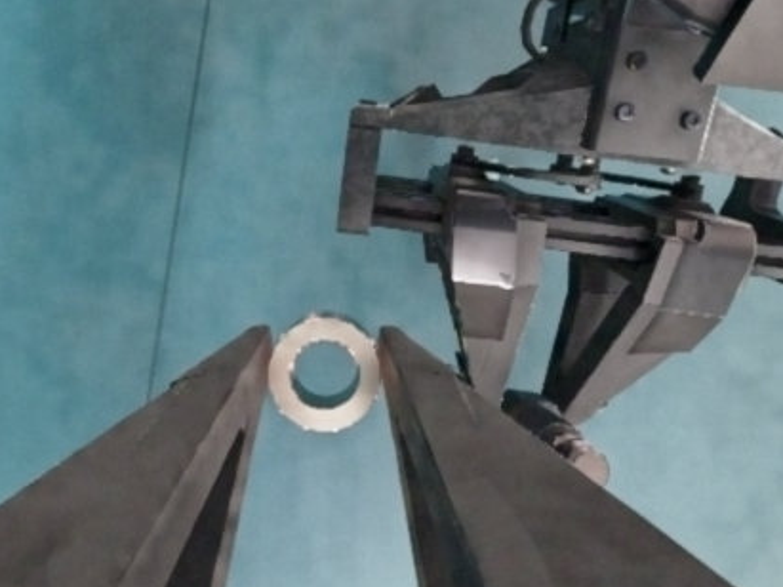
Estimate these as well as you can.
(1) how wide is the thick silvery-white ring at 343,404, more than 5cm? (yes/no)
Solution: No
